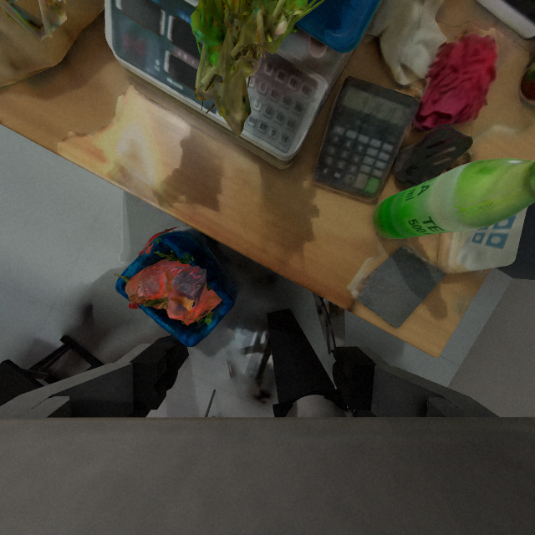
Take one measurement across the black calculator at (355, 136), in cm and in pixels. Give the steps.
Actual size ≈ 12.5 cm
Edges: (326, 127), (397, 151)
Size in pixels = sqrt((397 - 326)^2 + (151 - 127)^2) = 75 px
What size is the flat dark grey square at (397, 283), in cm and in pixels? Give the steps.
Actual size ≈ 13.4 cm
Edges: (373, 311), (421, 256)
Size in pixels = sqrt((421 - 373)^2 + (311 - 256)^2) = 73 px
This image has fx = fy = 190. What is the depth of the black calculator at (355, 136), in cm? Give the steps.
Distance from the camera = focal length * actual size / size in pixels = 190 * 12.5 / 75 = 31.7 cm
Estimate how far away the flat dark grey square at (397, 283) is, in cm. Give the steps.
Distance from the camera = focal length * actual size / size in pixels = 190 * 13.4 / 73 = 34.9 cm
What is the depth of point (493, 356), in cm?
106.9
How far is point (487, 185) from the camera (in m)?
0.18
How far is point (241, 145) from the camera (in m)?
0.32
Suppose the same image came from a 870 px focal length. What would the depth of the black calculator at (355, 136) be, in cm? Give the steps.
Distance from the camera = focal length * actual size / size in pixels = 870 * 12.5 / 75 = 145.0 cm
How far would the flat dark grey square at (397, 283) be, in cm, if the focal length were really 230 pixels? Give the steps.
Distance from the camera = focal length * actual size / size in pixels = 230 * 13.4 / 73 = 42.2 cm
